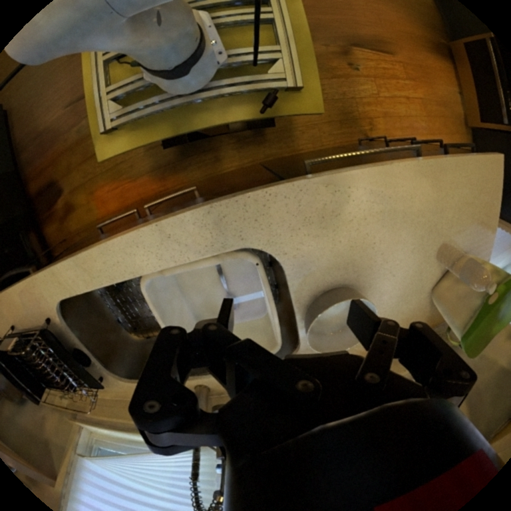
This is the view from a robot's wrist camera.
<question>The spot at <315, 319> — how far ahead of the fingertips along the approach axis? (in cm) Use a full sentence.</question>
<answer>Along the tool axis, the spot at <315, 319> sits beyond the tool tip by 24.4 cm.</answer>
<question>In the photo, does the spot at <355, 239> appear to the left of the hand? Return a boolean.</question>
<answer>false</answer>
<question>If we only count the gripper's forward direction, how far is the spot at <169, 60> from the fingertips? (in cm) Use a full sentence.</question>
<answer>Along where the gripper points, the separation between its tips and the spot at <169, 60> is 12.6 cm.</answer>
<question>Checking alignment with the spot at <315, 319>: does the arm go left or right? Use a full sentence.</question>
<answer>With the gripper as reference, the spot at <315, 319> sits to the right.</answer>
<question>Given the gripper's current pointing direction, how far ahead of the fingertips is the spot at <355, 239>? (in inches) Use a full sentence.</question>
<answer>The approach depth from the fingertips to the spot at <355, 239> is about 11.1 in.</answer>
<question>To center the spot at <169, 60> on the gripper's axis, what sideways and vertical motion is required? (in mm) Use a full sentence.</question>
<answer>The in-plane displacement from the gripper axis to the spot at <169, 60> amounts to 149 mm left and 297 mm up.</answer>
